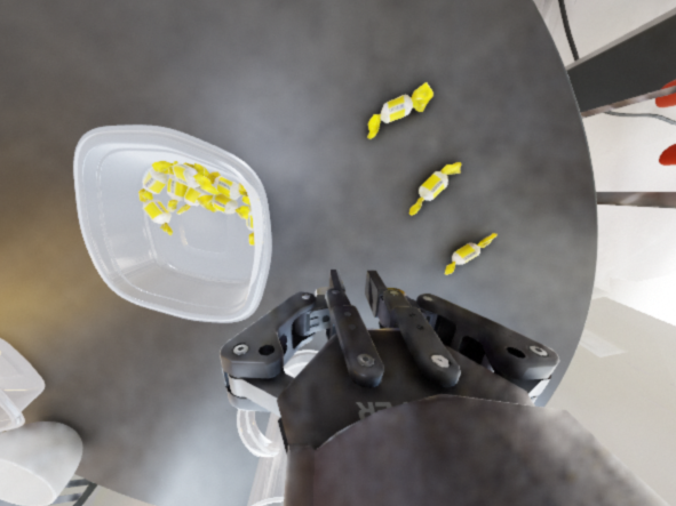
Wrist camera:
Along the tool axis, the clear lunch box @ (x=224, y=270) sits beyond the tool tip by 93mm.
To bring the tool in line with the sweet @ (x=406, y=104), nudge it right.
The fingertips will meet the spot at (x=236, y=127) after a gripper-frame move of 104mm left, 123mm up and 90mm forward.
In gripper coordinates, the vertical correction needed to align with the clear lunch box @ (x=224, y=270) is 26mm down.
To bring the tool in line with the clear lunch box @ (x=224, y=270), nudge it left.
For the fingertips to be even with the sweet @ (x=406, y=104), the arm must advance 62mm.
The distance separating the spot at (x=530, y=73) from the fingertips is 227mm.
